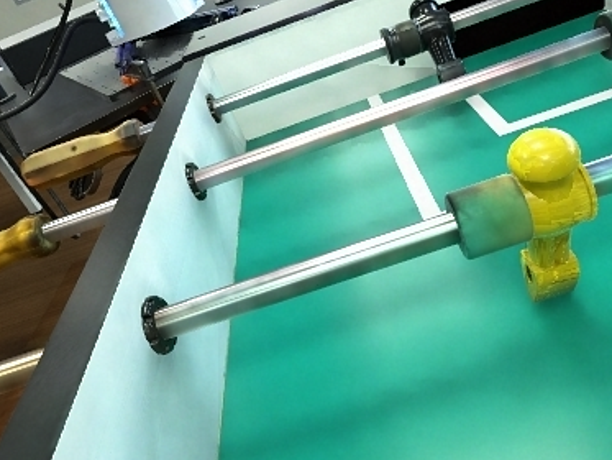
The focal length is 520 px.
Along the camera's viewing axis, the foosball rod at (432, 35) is 46.9 cm out.
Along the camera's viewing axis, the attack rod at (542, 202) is 22.3 cm out.
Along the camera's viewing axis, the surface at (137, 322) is 25.0 cm out.
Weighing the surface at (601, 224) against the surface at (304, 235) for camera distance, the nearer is the surface at (601, 224).
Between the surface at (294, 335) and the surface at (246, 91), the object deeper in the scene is the surface at (246, 91).
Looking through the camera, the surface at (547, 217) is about 22.5 cm away.
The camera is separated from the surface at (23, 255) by 40.1 cm.
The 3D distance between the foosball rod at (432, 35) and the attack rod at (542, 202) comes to 29.7 cm.
